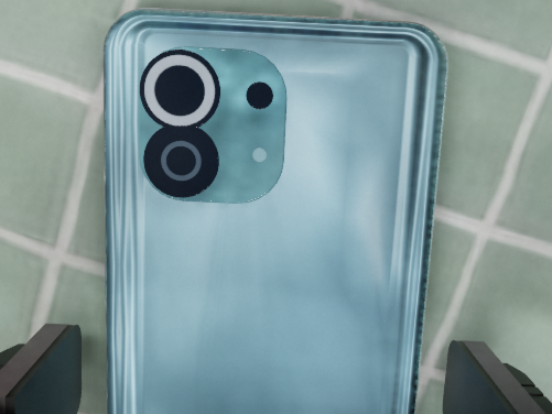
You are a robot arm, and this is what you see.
**Question:** depth from camera for the blue phone at (225, 271)
**Answer:** Close to 141 millimeters.

**Question:** depth from camera for the spot at (294, 54)
**Answer:** Close to 132 millimeters.

**Question:** depth from camera for the spot at (375, 145)
**Answer:** Close to 136 millimeters.

**Question:** depth from camera for the spot at (159, 76)
**Answer:** Close to 132 millimeters.

**Question:** depth from camera for the spot at (304, 160)
**Answer:** Close to 137 millimeters.

**Question:** depth from camera for the spot at (225, 17)
**Answer:** Close to 132 millimeters.

